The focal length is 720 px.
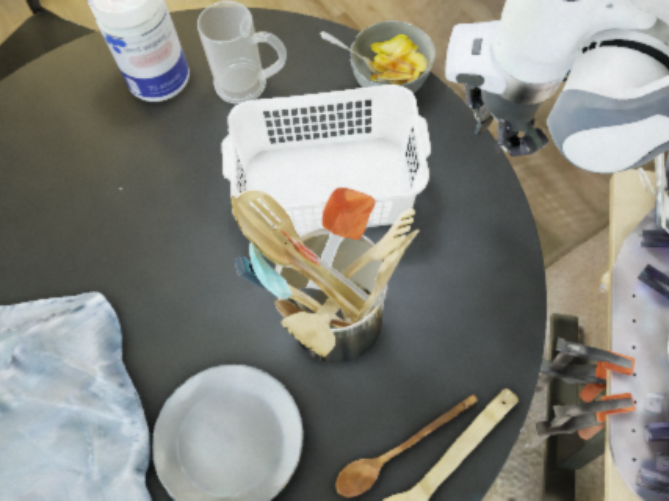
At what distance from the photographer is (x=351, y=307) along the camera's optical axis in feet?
3.251

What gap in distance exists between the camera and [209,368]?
1009 millimetres

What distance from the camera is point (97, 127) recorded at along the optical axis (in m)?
1.228

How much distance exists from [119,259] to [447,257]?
50.1cm

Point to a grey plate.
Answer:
(227,418)

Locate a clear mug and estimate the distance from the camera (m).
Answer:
(237, 32), 1.193 m

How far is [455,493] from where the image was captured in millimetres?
941

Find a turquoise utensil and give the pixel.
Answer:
(279,288)

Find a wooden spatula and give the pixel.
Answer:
(470, 439)

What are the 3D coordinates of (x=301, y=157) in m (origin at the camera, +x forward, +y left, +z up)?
(1.179, 0.054, 0.152)

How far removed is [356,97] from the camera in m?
1.102

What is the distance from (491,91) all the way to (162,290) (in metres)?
0.572

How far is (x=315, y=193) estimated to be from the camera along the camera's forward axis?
3.766 ft

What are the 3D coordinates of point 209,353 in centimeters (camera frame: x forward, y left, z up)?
(104.3, 18.0, -14.8)

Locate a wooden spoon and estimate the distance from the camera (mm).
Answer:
[356, 476], 953 mm

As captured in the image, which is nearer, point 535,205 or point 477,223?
point 477,223

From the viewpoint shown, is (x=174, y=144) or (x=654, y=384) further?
(x=174, y=144)

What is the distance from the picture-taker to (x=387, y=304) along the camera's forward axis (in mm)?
1062

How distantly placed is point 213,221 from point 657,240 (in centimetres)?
67.4

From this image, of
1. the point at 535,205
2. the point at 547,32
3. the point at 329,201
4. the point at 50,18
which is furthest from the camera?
the point at 535,205

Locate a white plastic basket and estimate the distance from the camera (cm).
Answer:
(372, 158), 117.1 cm

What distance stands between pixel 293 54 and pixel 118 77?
31.1 centimetres

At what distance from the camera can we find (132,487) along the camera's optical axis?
95.7 cm
